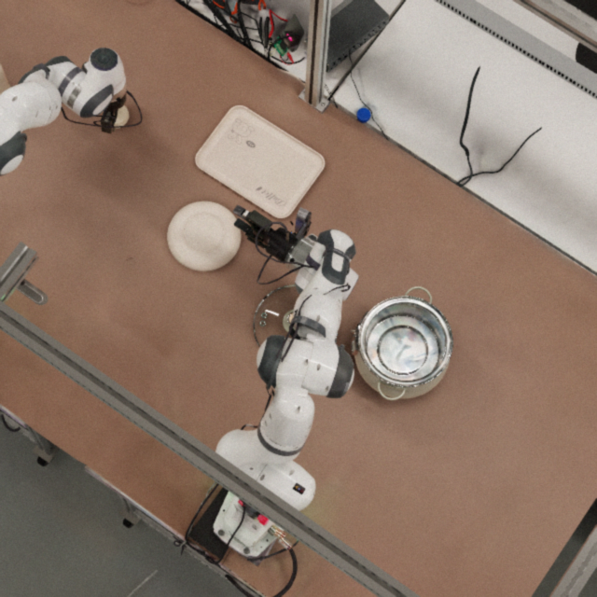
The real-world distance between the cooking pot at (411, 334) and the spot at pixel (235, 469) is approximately 1.33 m.
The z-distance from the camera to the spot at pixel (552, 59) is 4.53 m.
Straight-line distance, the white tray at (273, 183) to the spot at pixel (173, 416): 0.70 m.
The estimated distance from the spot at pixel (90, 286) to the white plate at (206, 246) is 0.33 m.
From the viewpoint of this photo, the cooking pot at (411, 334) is 4.26 m away.
